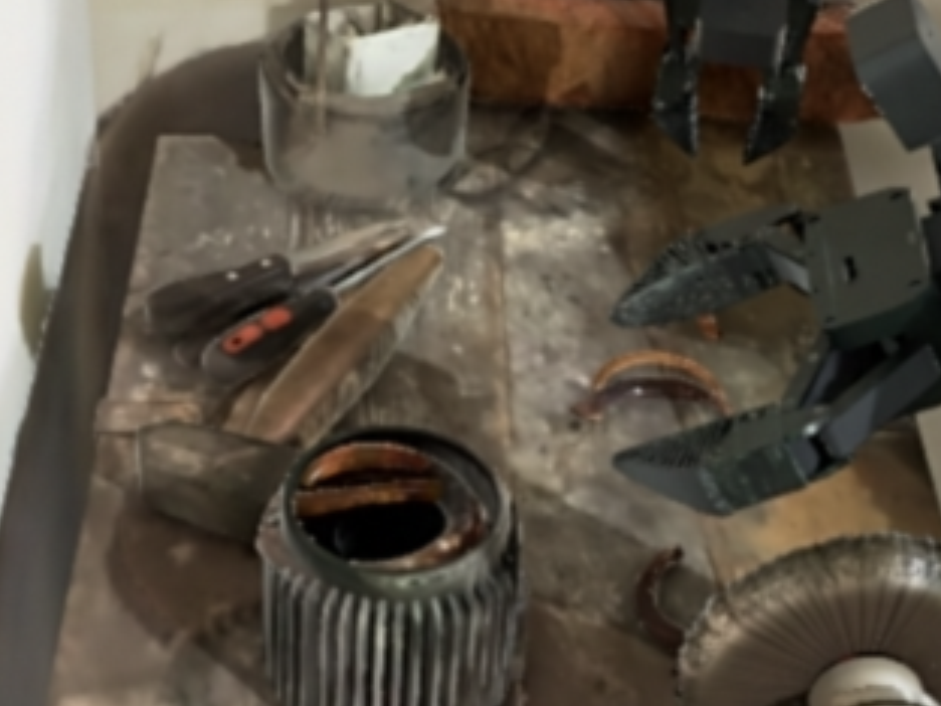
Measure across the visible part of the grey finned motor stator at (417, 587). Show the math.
True size ≈ 14.2 cm
Edge pixels: (262, 596), (527, 582)
Size in pixels = √((527 − 262)² + (596 − 582)²) = 265 px
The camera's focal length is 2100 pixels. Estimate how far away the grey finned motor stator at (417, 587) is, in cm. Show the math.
Distance from the camera = focal length × true size ÷ size in pixels = 2100 × 14.2 ÷ 265 = 112.5 cm
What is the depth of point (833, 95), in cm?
157.5
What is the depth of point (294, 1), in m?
1.715
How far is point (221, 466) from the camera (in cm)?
124.0
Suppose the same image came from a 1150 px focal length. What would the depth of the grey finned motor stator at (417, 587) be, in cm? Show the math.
Distance from the camera = focal length × true size ÷ size in pixels = 1150 × 14.2 ÷ 265 = 61.6 cm
